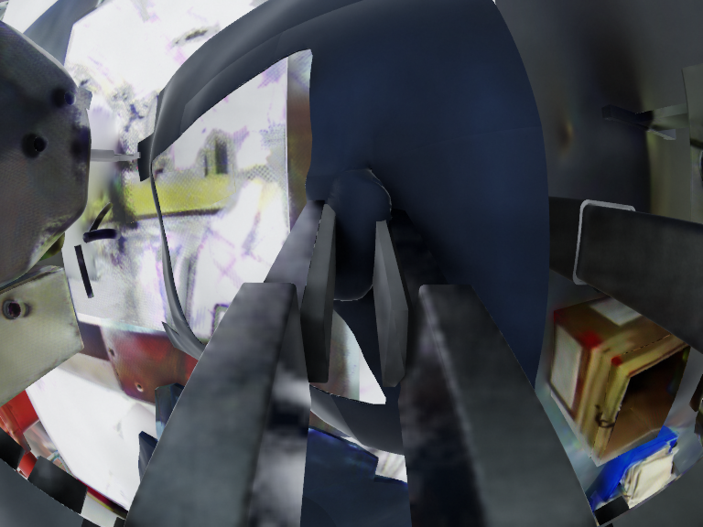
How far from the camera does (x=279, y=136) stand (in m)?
0.224

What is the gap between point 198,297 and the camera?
0.874 feet

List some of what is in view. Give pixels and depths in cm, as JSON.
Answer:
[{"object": "cardboard box", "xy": [621, 387], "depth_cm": 70.2}]

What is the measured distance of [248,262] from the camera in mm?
252

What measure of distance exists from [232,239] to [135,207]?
119 millimetres

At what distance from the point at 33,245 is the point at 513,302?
194mm

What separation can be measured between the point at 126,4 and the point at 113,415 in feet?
1.905

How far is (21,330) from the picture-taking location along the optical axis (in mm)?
85

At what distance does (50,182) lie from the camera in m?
0.100

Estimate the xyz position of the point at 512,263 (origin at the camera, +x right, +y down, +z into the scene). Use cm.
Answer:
(3.5, 0.0, 6.2)

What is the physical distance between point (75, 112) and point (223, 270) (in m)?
0.179

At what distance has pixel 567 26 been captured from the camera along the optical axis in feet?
2.911

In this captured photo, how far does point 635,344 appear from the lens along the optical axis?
77.1 centimetres

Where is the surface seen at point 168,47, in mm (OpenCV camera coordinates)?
(-177, -210, 210)

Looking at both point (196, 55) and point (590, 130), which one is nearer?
point (196, 55)

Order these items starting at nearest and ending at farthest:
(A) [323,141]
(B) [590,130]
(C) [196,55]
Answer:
(A) [323,141] < (C) [196,55] < (B) [590,130]

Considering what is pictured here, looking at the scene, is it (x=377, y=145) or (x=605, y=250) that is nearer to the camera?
(x=377, y=145)

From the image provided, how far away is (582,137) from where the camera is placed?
1.022 m
